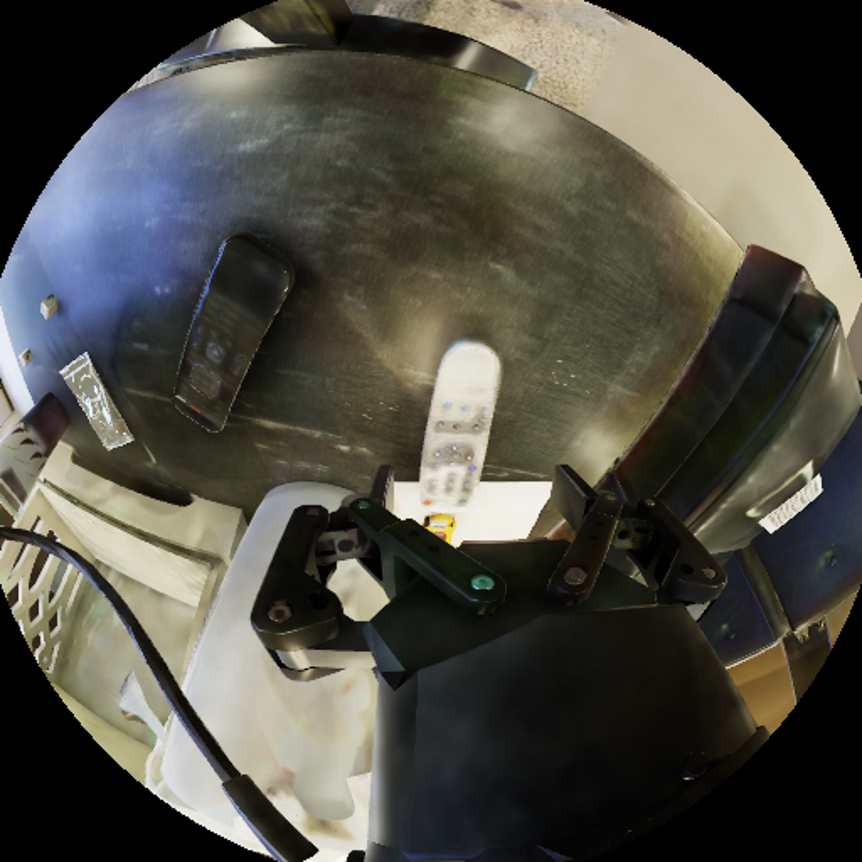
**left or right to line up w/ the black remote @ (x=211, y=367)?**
left

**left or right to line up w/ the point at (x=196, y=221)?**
left

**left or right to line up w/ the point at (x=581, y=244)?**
right

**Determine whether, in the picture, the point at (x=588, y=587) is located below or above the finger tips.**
below

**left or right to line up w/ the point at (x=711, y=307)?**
right

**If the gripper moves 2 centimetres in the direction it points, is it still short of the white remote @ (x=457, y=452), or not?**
yes

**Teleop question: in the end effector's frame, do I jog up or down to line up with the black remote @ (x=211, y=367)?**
up

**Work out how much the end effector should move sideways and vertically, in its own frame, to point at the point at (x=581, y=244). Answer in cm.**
right: 6.6 centimetres / up: 13.2 centimetres

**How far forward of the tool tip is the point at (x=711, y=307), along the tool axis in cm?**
about 2.4 centimetres

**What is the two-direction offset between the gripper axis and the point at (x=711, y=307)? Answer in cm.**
right: 19.6 centimetres / up: 11.5 centimetres

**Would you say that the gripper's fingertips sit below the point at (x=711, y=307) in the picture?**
yes

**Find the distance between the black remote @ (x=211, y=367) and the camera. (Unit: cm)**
about 17.4 centimetres

